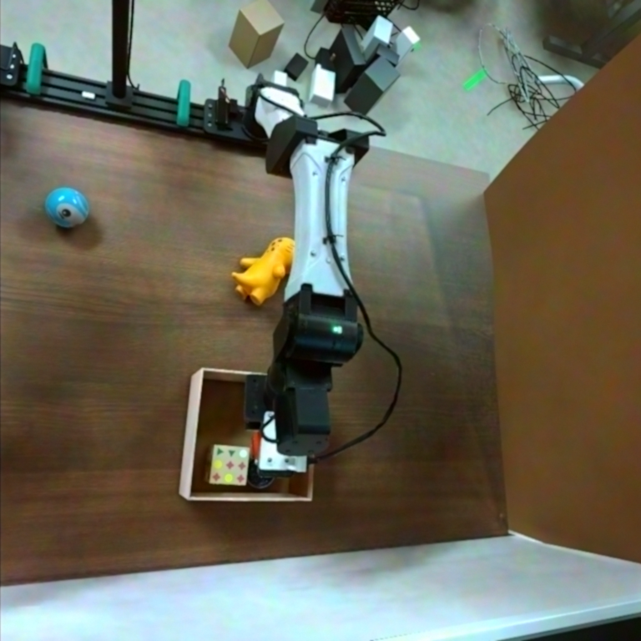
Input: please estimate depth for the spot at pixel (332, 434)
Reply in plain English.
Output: Close to 90.6cm.
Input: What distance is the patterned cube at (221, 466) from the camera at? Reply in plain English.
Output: 76.5cm from the camera.
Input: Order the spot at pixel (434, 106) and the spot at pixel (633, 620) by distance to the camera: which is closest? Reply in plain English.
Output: The spot at pixel (633, 620) is closer.
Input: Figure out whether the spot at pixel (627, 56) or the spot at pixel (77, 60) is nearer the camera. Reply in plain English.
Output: The spot at pixel (627, 56), it seems.
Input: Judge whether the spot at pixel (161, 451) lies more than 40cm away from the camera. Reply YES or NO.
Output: YES
